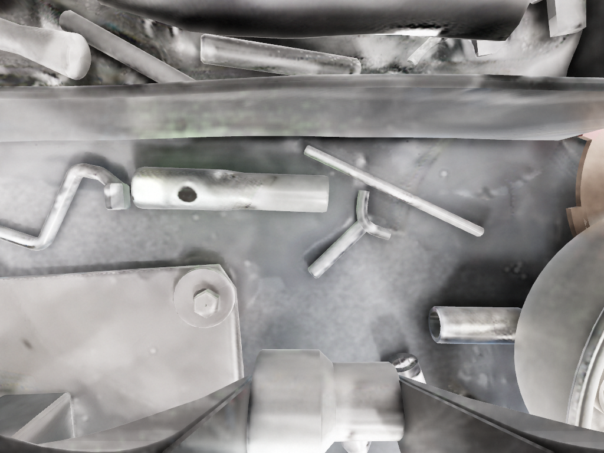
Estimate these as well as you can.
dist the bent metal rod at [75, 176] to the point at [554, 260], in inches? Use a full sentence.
From the bent metal rod at [75, 176] to the point at [554, 260] it is 9.5 in.
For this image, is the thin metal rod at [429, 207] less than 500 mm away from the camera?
Yes
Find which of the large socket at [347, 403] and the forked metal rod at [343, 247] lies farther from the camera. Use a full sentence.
Measured from the camera, the farther of the large socket at [347, 403] and the forked metal rod at [343, 247] is the forked metal rod.
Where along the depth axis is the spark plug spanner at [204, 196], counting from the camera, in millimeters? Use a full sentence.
Looking through the camera, the spark plug spanner at [204, 196] is about 170 mm away.
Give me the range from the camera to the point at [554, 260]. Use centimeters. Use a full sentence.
The camera sees the point at [554, 260] at a depth of 15.4 cm.
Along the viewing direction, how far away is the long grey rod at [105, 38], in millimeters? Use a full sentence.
From where the picture was taken, the long grey rod at [105, 38] is about 130 mm away.
